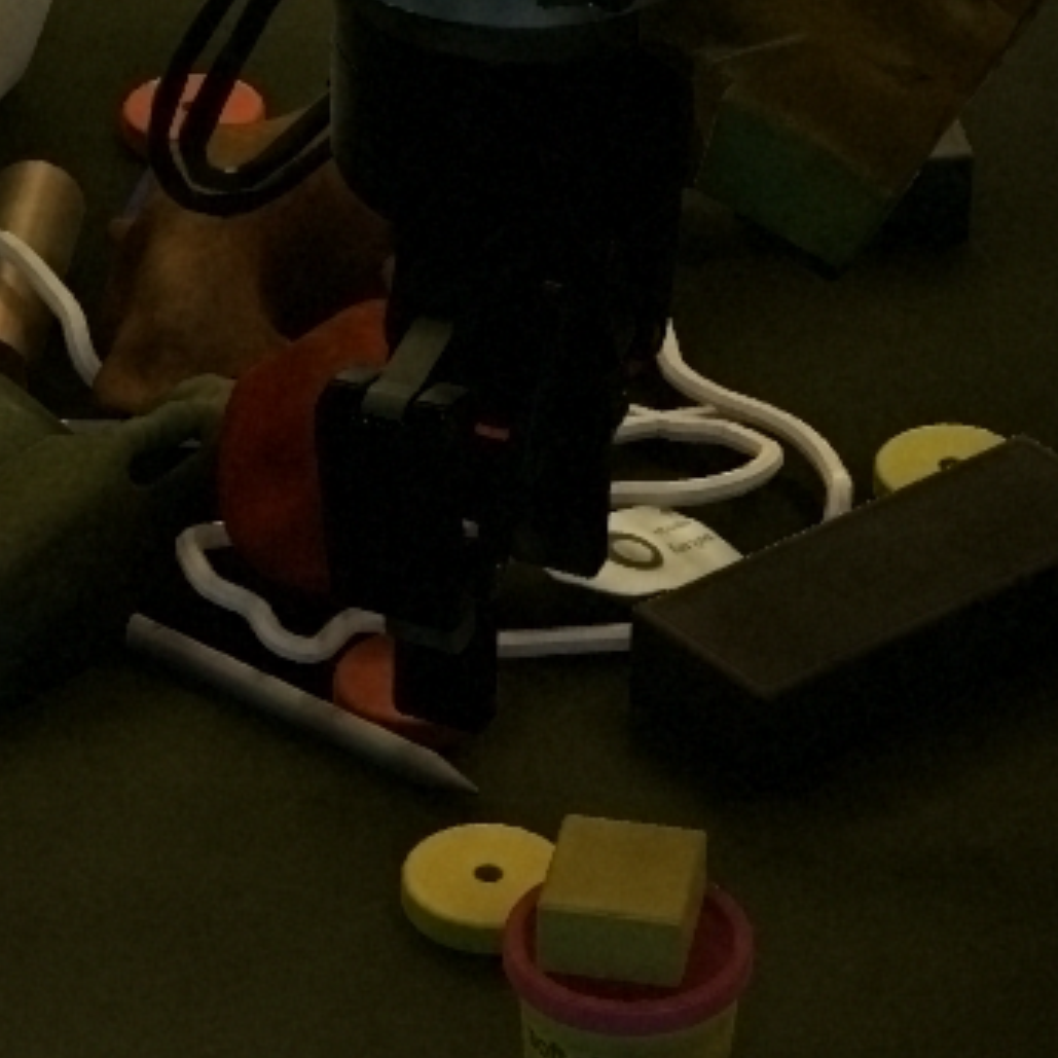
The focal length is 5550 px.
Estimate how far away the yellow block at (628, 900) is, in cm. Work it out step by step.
Real span ≈ 3.3 cm
Endpoints: (543, 890), (699, 910)
Apparent span = √((699 − 543)² + (910 − 890)²) = 157 px
Distance from the camera = focal length × real span / apparent span = 5550 × 3.3 / 157 = 116.7 cm
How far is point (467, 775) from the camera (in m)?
1.29
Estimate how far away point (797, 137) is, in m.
1.04
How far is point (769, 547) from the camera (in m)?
1.32
